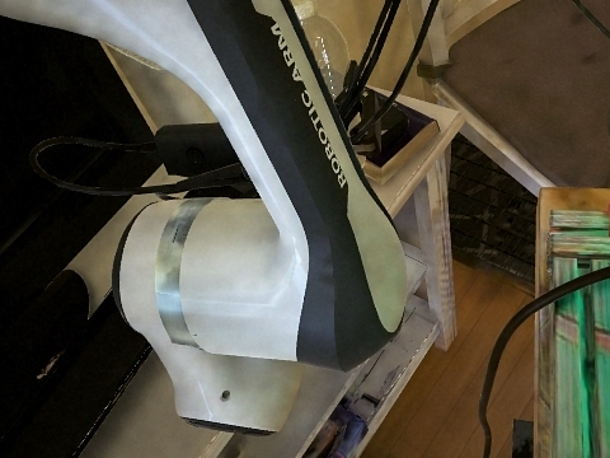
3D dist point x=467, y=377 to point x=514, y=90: 577 millimetres
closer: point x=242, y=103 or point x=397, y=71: Point x=242, y=103
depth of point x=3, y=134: 565 millimetres
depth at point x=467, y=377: 1163 millimetres
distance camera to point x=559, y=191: 474 millimetres
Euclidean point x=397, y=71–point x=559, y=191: 909 millimetres
